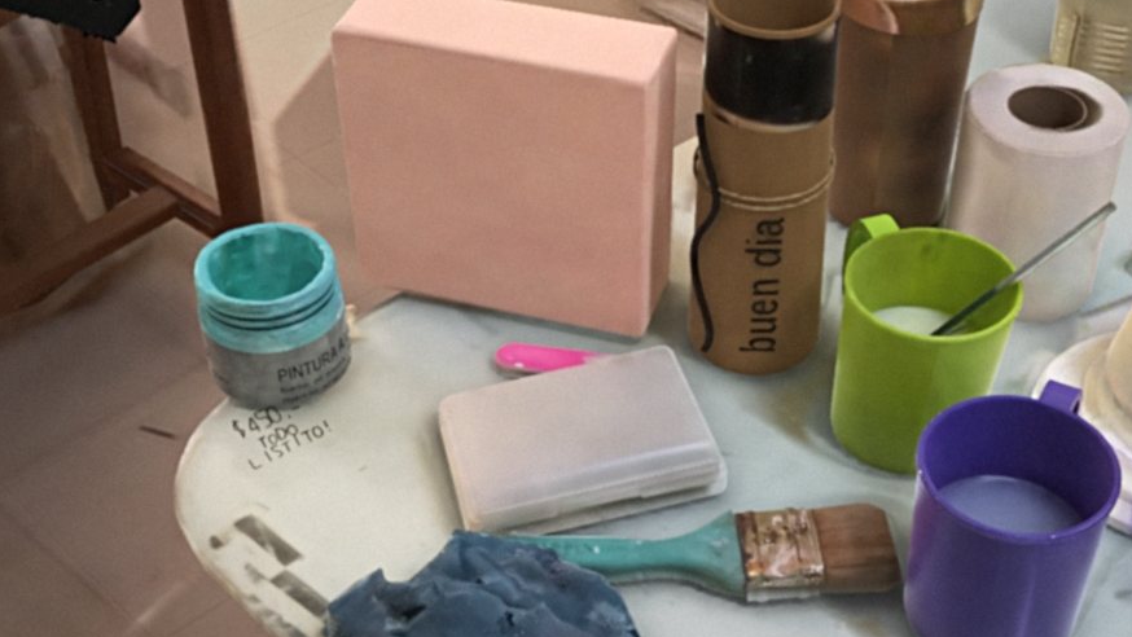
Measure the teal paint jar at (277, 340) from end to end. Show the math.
Real size ≈ 9.2 cm
Endpoints: (255, 225), (290, 403)
Size in the image = √((290 − 255)² + (403 − 225)²) = 181 px
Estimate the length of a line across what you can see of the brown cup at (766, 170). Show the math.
Real size ≈ 6.8 cm
Endpoints: (693, 167), (833, 173)
Size in the image = √((833 − 693)² + (173 − 167)²) = 140 px
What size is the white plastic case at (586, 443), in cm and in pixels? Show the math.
Real size ≈ 12.4 cm
Endpoints: (452, 475), (703, 416)
Size in the image = √((703 − 452)² + (475 − 416)²) = 258 px
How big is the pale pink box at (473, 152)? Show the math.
Real size ≈ 16.9 cm
Endpoints: (342, 131), (671, 185)
Size in the image = √((671 − 342)² + (185 − 131)²) = 333 px
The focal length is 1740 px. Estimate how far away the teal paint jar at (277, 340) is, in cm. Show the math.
Distance from the camera = focal length × real size / size in the image = 1740 × 9.2 / 181 = 88.4 cm
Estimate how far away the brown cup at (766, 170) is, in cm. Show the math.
Distance from the camera = focal length × real size / size in the image = 1740 × 6.8 / 140 = 84.5 cm
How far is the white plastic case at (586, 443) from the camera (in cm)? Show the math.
Distance from the camera = focal length × real size / size in the image = 1740 × 12.4 / 258 = 83.6 cm
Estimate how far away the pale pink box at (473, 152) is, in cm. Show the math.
Distance from the camera = focal length × real size / size in the image = 1740 × 16.9 / 333 = 88.3 cm
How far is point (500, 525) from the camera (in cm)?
80.3
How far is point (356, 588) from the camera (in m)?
0.737
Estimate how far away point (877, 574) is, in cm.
78.9
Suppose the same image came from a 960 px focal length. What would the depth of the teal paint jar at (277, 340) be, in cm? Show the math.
Distance from the camera = focal length × real size / size in the image = 960 × 9.2 / 181 = 48.8 cm
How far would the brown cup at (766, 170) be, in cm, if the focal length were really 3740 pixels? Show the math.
Distance from the camera = focal length × real size / size in the image = 3740 × 6.8 / 140 = 181.7 cm
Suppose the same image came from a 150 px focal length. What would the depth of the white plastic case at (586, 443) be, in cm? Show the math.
Distance from the camera = focal length × real size / size in the image = 150 × 12.4 / 258 = 7.2 cm
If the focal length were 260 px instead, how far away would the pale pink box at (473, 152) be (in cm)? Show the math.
Distance from the camera = focal length × real size / size in the image = 260 × 16.9 / 333 = 13.2 cm
